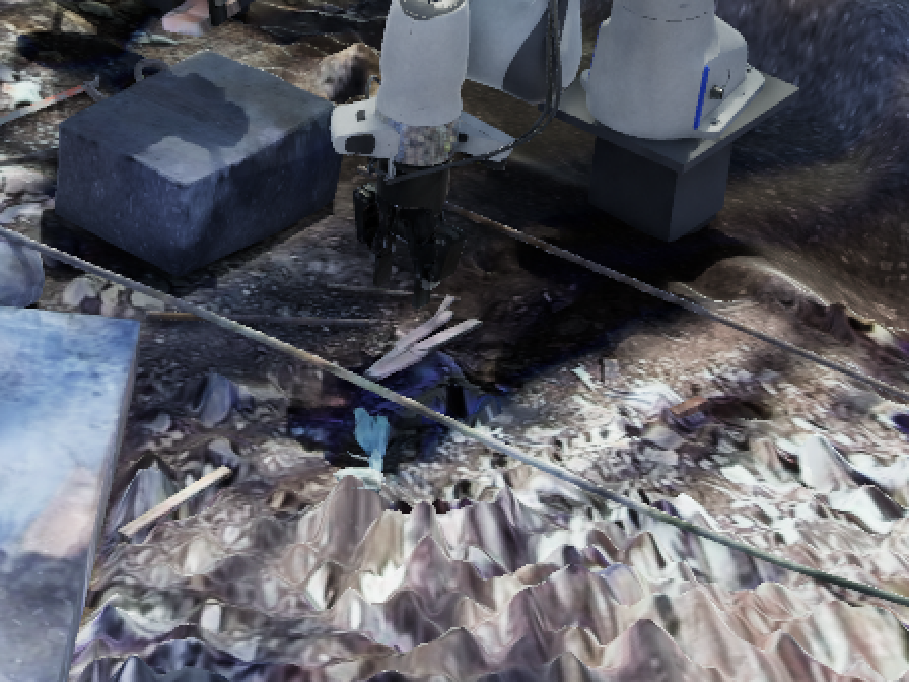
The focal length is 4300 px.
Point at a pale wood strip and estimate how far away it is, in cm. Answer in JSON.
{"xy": [396, 360], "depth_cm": 456.5}
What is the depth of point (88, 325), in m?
4.43
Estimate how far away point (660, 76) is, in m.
4.76
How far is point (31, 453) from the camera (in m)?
4.22
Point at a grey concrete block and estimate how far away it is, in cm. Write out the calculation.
Position in the image: (195, 122)
Edge pixels: (75, 223), (324, 98)
Apparent size = sqrt((324 - 75)**2 + (223 - 98)**2) = 279 px
Actual size ~ 31.9 cm
Distance = focal length * actual size / apparent size = 4300 * 31.9 / 279 = 491.6 cm
